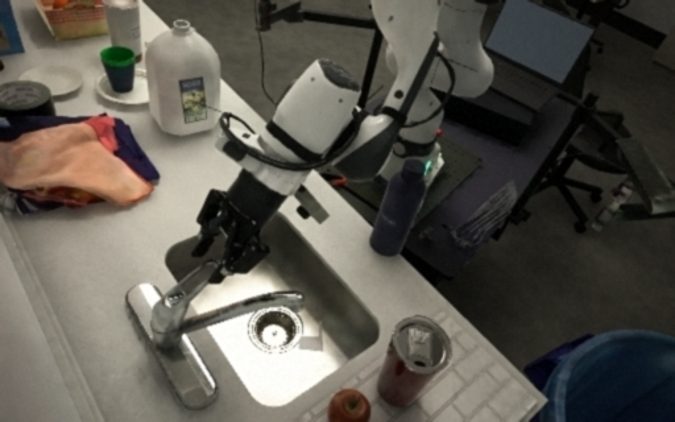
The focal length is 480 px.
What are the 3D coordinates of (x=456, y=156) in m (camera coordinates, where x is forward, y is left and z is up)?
(1.513, -0.377, 0.173)

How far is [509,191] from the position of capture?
143.2cm

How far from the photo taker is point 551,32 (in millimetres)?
1715

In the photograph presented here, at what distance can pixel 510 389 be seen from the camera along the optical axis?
82.7 centimetres

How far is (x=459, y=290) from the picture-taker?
83.42 inches

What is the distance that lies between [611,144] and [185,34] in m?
0.969

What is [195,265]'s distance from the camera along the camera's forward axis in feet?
3.374

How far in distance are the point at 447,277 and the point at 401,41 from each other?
2.106ft

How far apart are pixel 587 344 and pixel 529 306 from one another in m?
1.221

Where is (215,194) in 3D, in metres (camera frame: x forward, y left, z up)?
(0.715, 0.182, 0.025)

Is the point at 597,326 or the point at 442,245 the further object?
the point at 597,326

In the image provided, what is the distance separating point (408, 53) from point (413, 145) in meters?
0.531

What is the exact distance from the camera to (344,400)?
705 mm

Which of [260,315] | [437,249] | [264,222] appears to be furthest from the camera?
[437,249]

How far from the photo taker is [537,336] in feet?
6.615

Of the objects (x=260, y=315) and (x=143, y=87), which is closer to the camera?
(x=260, y=315)

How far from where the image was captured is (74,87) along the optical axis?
3.937 ft
